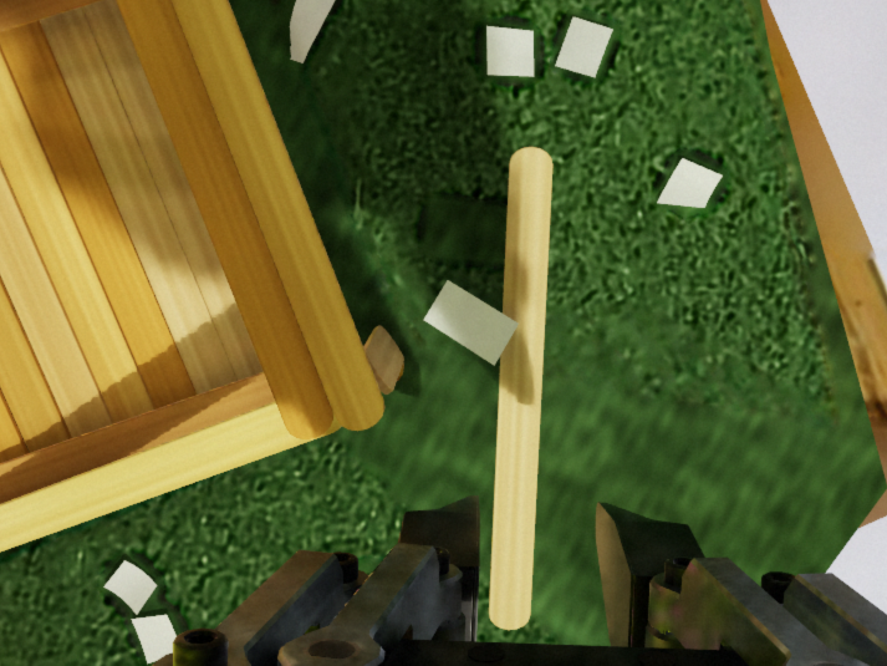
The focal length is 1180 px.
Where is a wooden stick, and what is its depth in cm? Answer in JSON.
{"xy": [513, 478], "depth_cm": 26.7}
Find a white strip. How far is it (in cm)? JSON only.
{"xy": [305, 14], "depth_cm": 25.7}
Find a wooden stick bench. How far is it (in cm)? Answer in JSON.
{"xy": [215, 354], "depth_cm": 26.2}
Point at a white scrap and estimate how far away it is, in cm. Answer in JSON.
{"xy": [504, 59], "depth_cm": 25.7}
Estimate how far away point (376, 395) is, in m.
0.223
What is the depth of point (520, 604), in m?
0.269
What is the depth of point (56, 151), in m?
0.257
